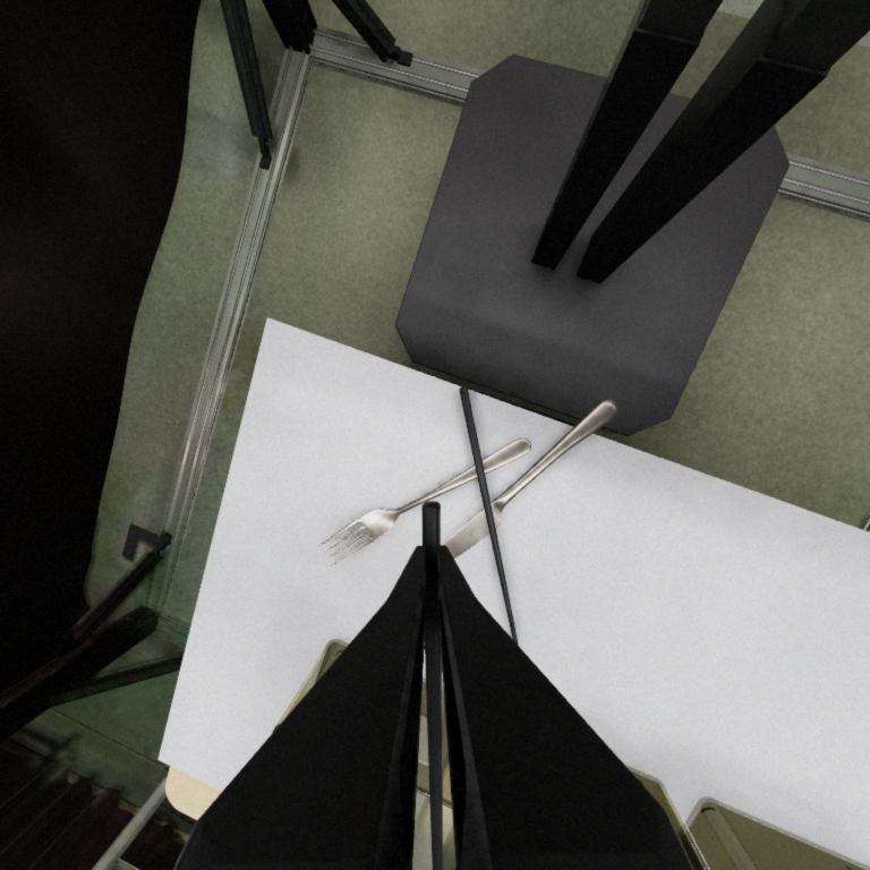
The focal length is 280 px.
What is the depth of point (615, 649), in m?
0.237
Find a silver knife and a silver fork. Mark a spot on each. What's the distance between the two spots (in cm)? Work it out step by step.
Silver knife: at (590, 425), depth ≈ 21.4 cm
Silver fork: at (384, 518), depth ≈ 24.7 cm
Gap across the image ≈ 18.5 cm
Depth gap = 24.7 - 21.4 = 3.3 cm
Distance = sqrt(gap across the image^2 + depth gap^2) = sqrt(18.5^2 + 3.3^2) = 18.8 cm
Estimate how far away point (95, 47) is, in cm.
65.7
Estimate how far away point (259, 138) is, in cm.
78.0
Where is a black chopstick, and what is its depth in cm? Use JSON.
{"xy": [482, 471], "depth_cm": 22.2}
